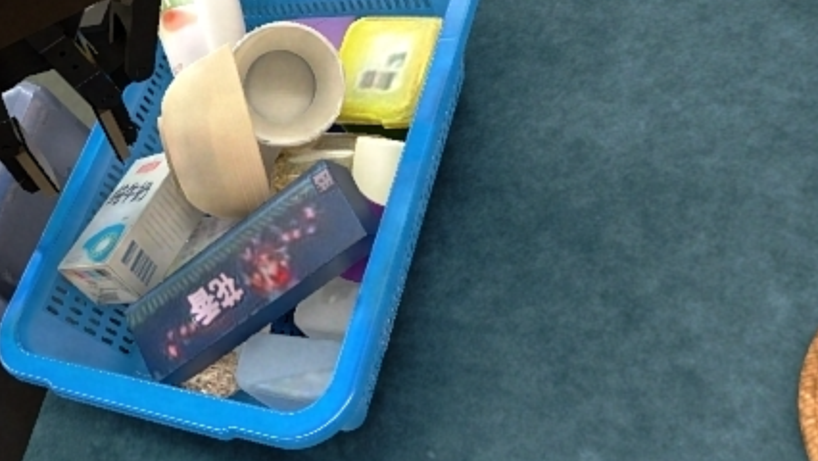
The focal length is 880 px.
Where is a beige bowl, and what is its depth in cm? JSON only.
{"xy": [204, 135], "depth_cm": 52.5}
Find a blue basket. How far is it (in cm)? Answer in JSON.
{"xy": [22, 329], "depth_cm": 58.2}
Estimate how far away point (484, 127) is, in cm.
63.5
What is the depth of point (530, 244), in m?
0.57
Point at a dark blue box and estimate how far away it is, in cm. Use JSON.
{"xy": [279, 244], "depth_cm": 52.2}
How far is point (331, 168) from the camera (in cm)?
51.8
